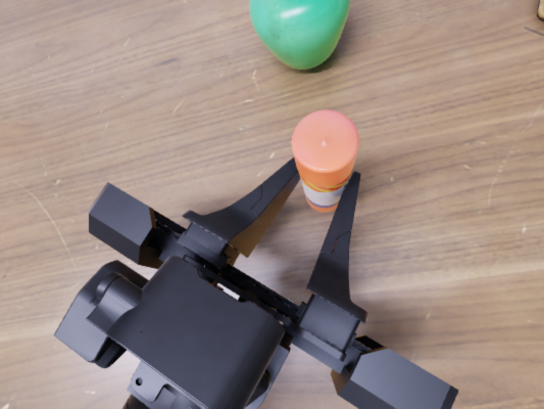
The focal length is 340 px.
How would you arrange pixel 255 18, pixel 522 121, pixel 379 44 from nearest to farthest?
pixel 255 18 < pixel 522 121 < pixel 379 44

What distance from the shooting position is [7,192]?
1.022 ft

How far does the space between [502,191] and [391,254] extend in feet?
0.293

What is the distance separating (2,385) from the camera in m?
0.279

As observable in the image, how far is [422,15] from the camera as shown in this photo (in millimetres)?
284

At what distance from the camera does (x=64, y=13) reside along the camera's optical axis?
0.339 metres

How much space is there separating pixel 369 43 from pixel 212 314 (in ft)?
0.867

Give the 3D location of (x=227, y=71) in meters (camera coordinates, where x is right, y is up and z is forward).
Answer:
(-0.039, 0.116, 0.301)

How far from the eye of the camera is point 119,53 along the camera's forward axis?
320 millimetres

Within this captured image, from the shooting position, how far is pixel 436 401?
0.134 m

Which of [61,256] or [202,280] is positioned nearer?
[202,280]

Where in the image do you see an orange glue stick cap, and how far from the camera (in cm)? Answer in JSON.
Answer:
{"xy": [324, 167], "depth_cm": 13.8}

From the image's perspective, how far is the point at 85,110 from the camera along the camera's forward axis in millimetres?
315

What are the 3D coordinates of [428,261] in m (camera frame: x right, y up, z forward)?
(0.111, -0.040, 0.250)

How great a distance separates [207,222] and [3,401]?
268 millimetres

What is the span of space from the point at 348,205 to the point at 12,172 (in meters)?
0.314

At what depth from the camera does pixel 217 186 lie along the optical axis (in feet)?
0.928

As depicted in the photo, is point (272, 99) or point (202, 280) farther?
point (272, 99)
